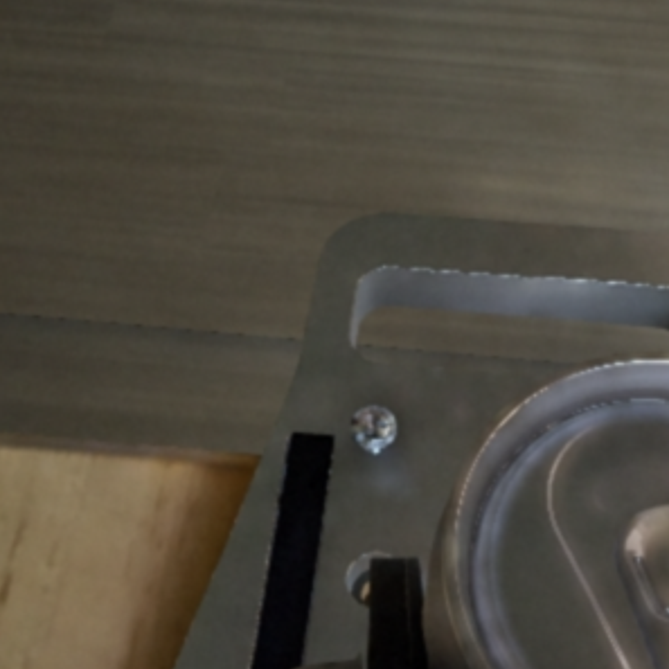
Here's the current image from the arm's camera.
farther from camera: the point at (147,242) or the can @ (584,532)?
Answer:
The point at (147,242).
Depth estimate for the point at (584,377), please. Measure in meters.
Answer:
0.128 meters.
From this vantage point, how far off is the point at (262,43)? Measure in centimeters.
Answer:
144.7 centimeters.
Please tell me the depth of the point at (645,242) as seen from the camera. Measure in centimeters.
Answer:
32.2 centimeters.
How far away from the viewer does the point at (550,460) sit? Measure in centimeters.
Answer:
12.5 centimeters.
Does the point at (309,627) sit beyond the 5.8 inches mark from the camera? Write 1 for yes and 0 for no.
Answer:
1
